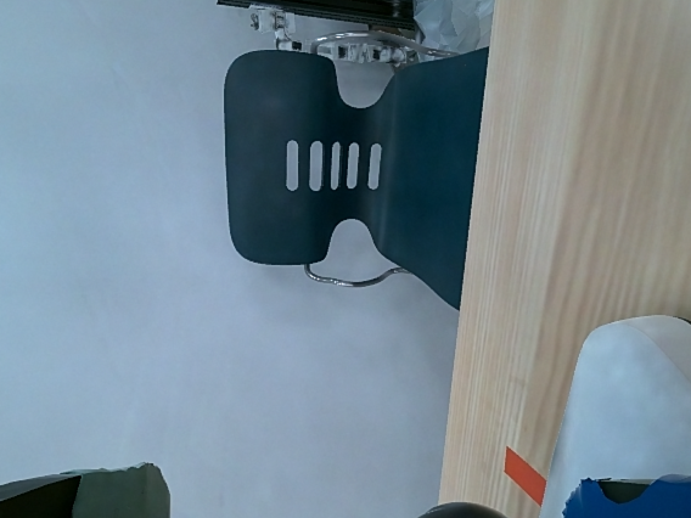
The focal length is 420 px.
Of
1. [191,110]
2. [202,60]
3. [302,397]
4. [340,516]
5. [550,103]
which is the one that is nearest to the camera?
[550,103]

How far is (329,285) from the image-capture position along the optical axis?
1.107 metres

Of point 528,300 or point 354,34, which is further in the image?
point 354,34

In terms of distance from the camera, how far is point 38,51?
121.0 centimetres

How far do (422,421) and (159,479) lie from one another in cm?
98.3

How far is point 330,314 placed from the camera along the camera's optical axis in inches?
41.88

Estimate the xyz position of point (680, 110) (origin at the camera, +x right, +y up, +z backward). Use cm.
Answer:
(13.6, 6.0, -18.1)

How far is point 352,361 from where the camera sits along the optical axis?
1016mm

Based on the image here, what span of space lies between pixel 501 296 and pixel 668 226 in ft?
0.346

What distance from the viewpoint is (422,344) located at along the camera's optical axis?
110.0 centimetres

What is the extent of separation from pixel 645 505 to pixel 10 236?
116.9 cm

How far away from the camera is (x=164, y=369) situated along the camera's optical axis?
2.874 feet

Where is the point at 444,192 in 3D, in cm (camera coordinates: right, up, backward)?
(19.5, 12.8, -85.3)

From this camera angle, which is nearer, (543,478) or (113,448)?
(543,478)

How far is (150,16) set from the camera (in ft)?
4.678

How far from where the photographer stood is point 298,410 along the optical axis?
91.7cm

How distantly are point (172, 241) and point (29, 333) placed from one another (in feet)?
1.165

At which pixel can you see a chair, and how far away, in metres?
(431, 190), 0.906 metres
